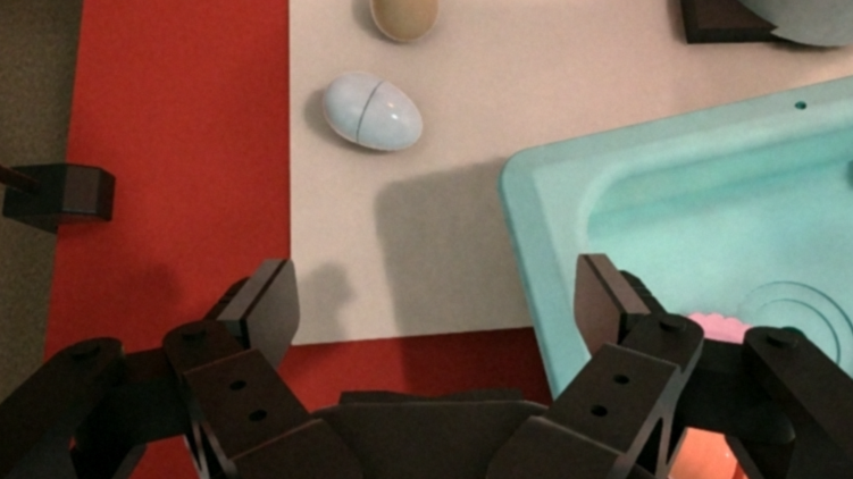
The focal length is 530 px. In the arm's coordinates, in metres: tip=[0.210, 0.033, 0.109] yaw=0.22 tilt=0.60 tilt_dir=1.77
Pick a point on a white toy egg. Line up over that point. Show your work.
White toy egg: pixel (383, 109)
Spot straight below the gripper: (437, 321)
Offset right in the image ≈ -0.029 m
Offset up in the image ≈ 0.114 m
Image right, in the arm's axes = (cos(yaw), sin(yaw)) = (cos(0.22), sin(0.22)) = (0.976, 0.218)
Image up, in the arm's axes = (-sin(yaw), cos(yaw)) = (-0.218, 0.976)
Move = offset right × image right + offset up × image up = -0.029 × (0.976, 0.218) + 0.114 × (-0.218, 0.976) = (-0.053, 0.105) m
Target = tip + move = (0.210, 0.033) + (-0.053, 0.105) = (0.157, 0.138) m
Length of the move = √((-0.053)² + 0.105²) = 0.118 m
Lined up to begin with (within 0.02 m)? 0.118 ≥ 0.02, so no
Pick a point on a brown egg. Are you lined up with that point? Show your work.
Brown egg: pixel (416, 8)
Spot straight below the gripper: (437, 321)
Offset right in the image ≈ -0.010 m
Offset up in the image ≈ 0.183 m
Image right, in the arm's axes = (cos(yaw), sin(yaw)) = (cos(0.22), sin(0.22)) = (0.976, 0.218)
Image up, in the arm's axes = (-sin(yaw), cos(yaw)) = (-0.218, 0.976)
Move = offset right × image right + offset up × image up = -0.010 × (0.976, 0.218) + 0.183 × (-0.218, 0.976) = (-0.050, 0.176) m
Target = tip + move = (0.210, 0.033) + (-0.050, 0.176) = (0.160, 0.209) m
Length of the move = √((-0.050)² + 0.176²) = 0.183 m
Lined up (within 0.02 m)? 0.183 ≥ 0.02, so no
